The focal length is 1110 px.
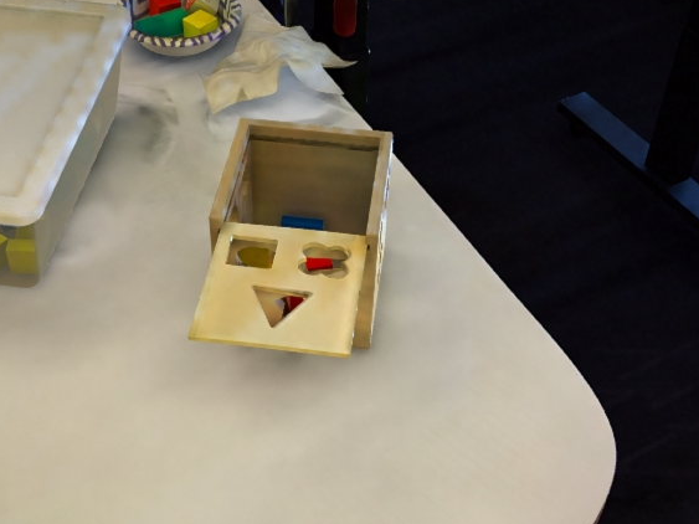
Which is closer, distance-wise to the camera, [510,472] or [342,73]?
[510,472]

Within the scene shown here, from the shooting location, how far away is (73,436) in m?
0.93

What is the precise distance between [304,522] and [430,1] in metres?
2.16

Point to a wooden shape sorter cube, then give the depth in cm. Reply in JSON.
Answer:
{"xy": [348, 199], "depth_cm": 105.8}

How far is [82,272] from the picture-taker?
42.08 inches

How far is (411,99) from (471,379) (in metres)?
1.62

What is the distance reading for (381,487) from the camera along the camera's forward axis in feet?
2.97

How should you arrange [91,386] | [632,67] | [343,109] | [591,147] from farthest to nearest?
[632,67]
[591,147]
[343,109]
[91,386]

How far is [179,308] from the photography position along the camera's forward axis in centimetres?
104.0

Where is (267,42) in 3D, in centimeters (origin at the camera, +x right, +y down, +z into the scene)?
(-9.5, -25.3, 128.9)

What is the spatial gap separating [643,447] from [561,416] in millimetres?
971

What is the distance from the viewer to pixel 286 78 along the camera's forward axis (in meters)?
1.30

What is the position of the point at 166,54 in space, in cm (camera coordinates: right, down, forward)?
(-21.6, -24.6, 131.6)

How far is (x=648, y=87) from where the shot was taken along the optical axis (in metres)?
2.61

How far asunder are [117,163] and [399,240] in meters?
0.32

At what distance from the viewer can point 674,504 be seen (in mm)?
1787

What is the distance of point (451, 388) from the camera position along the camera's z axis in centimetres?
98.3

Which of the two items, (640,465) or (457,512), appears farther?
(640,465)
